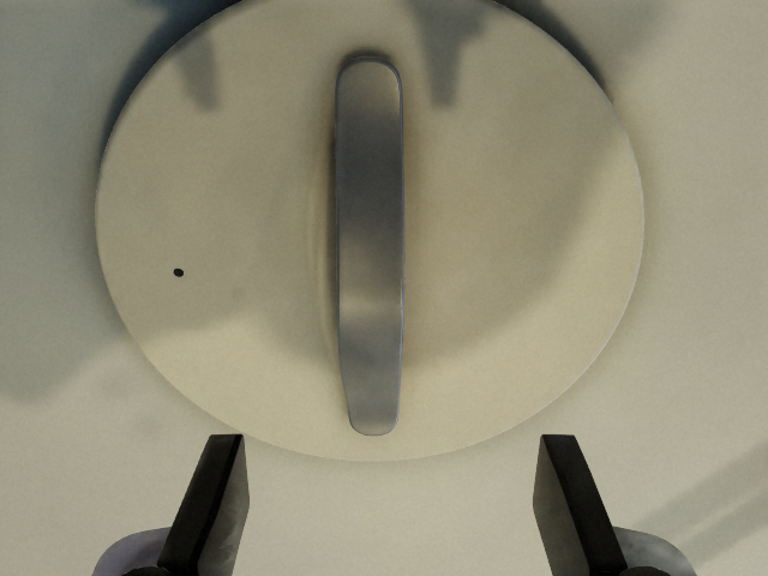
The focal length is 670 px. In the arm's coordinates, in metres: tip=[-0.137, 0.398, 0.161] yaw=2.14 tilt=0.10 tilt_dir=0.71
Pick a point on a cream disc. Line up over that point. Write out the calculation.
Cream disc: pixel (408, 253)
Going straight down, the gripper lands at: (386, 286)
Error right in the image ≈ 0.009 m
Error up in the image ≈ -0.003 m
Image right, in the arm's axes = (cos(yaw), sin(yaw)) = (cos(2.14), sin(2.14)) = (-0.539, 0.842)
Image up, in the arm's axes = (-sin(yaw), cos(yaw)) = (-0.842, -0.539)
Move = error right * image right + error up * image up = 0.009 * (-0.539, 0.842) + (-0.003) * (-0.842, -0.539) = (-0.002, 0.009) m
Target = tip + move = (-0.137, 0.398) + (-0.002, 0.009) = (-0.139, 0.407) m
Length of the move = sqrt((-0.002)^2 + 0.009^2) = 0.009 m
Lined up before the move (within 0.02 m)? 0.009 < 0.02, so yes
